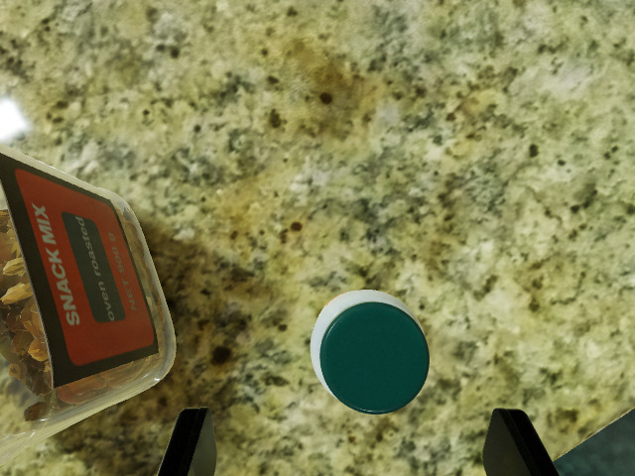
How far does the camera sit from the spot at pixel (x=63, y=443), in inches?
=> 10.0 in
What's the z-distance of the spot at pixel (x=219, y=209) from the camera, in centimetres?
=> 27.0 cm
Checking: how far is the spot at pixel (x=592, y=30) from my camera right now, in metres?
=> 0.279 m
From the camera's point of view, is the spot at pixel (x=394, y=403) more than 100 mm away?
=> yes
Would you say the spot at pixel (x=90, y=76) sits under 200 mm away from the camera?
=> no
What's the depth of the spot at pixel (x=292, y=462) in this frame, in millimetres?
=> 248 mm
